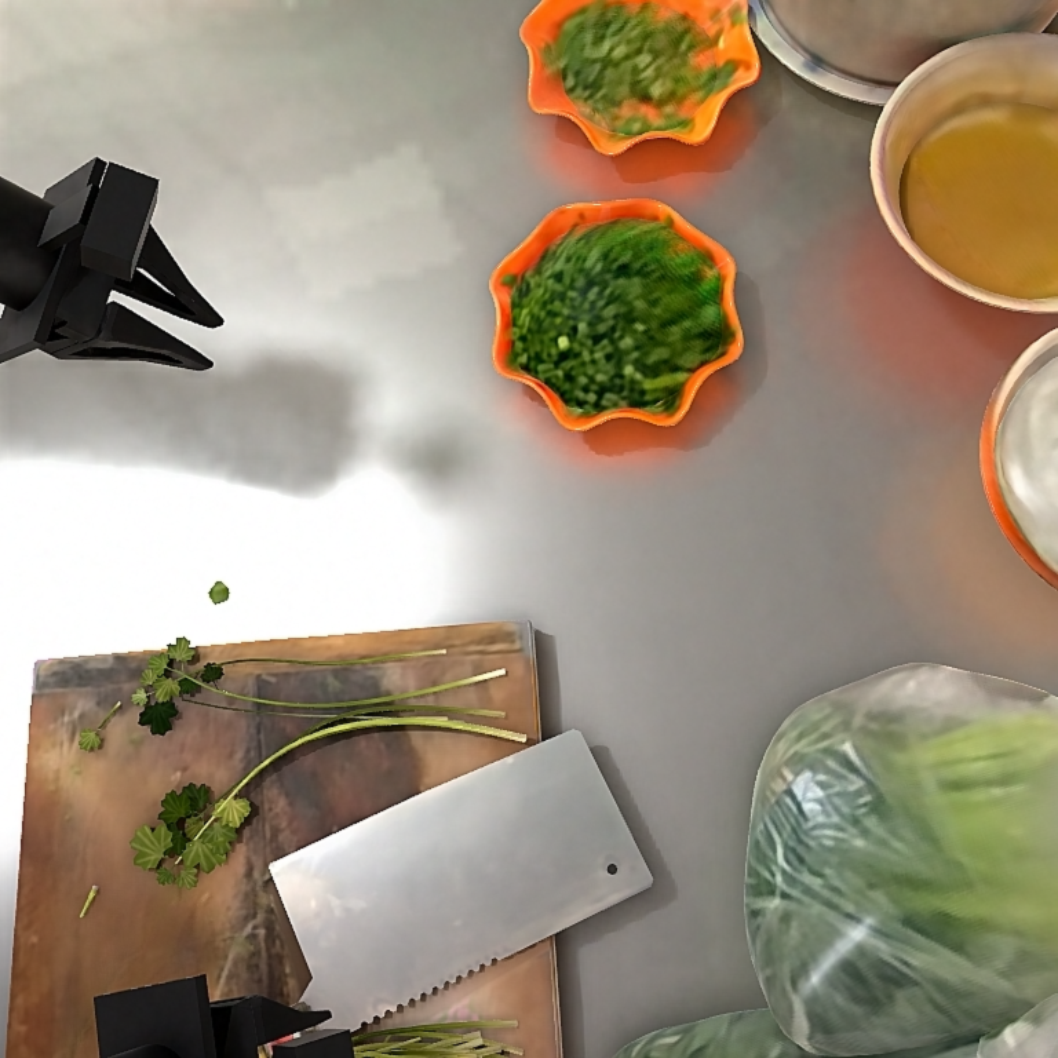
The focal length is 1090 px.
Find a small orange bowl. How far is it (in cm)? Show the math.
Pixel: (730, 26)
Opposite edges: (529, 78), (759, 78)
Span in pixels = 759 - 529 = 230 px
Real span ≈ 15.4 cm
Depth = focal length * real span / span in pixels = 1090 * 15.4 / 230 = 73.0 cm
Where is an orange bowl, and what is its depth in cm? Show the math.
Pixel: (555, 222)
Opposite edges: (496, 322), (735, 307)
Span in pixels = sqrt((735 - 496)^2 + (322 - 307)^2) = 239 px
Real span ≈ 14.9 cm
Depth = focal length * real span / span in pixels = 1090 * 14.9 / 239 = 68.0 cm
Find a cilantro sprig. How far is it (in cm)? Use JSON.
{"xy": [177, 803], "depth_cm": 62.7}
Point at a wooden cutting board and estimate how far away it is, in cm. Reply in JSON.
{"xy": [64, 958], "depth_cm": 61.5}
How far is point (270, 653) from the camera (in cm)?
65.3
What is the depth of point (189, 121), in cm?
79.1
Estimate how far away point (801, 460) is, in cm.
69.0
